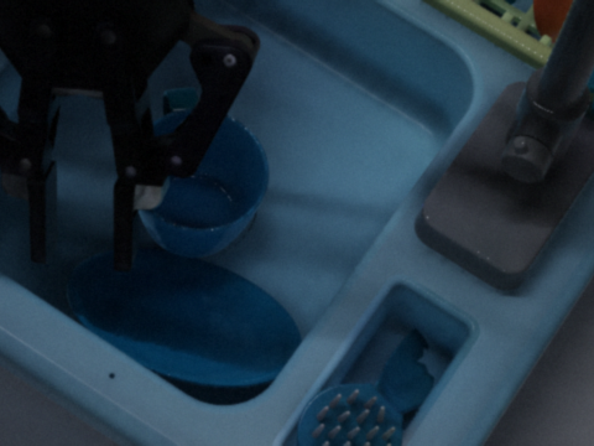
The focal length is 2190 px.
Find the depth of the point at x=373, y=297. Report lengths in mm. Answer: 874 millimetres
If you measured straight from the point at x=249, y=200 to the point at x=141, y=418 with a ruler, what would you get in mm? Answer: 134 millimetres
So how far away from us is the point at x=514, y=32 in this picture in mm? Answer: 929 millimetres
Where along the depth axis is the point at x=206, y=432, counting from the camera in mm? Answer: 840 millimetres
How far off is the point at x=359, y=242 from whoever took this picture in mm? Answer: 949 millimetres
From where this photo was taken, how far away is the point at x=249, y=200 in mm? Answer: 935 millimetres
